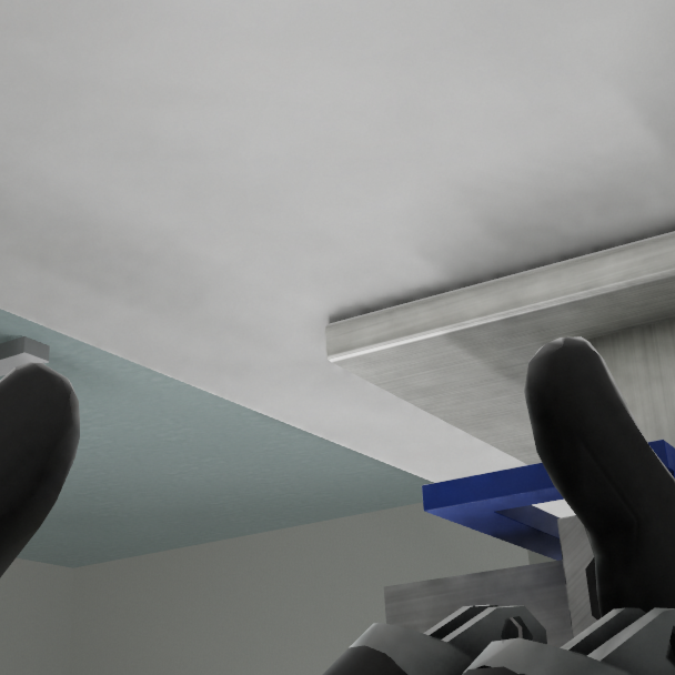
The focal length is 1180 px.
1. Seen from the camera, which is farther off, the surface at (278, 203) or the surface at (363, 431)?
surface at (363, 431)
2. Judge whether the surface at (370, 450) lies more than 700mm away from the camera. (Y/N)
N.
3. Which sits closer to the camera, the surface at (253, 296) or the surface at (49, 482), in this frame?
surface at (49, 482)
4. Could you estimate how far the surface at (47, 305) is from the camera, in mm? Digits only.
290
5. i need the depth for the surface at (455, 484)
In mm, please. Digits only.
265
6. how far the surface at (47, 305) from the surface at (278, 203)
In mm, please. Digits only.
76
